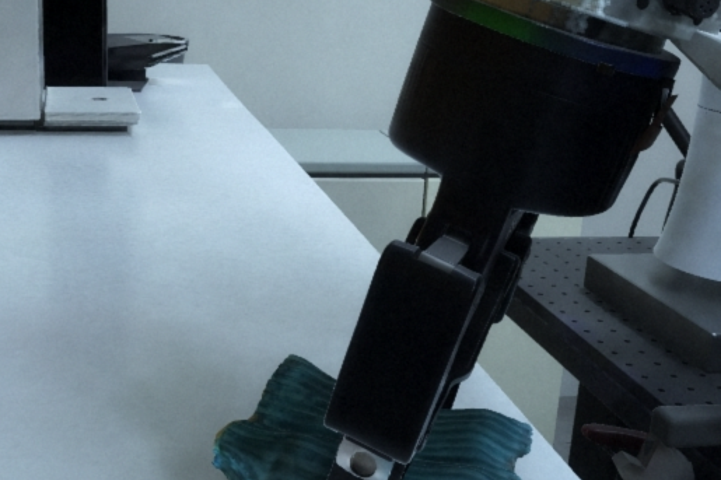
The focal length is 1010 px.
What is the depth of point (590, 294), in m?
1.00
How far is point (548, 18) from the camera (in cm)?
27.6
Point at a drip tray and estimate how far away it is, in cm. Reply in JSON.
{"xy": [105, 114], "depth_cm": 104.6}
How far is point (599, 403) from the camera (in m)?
0.97
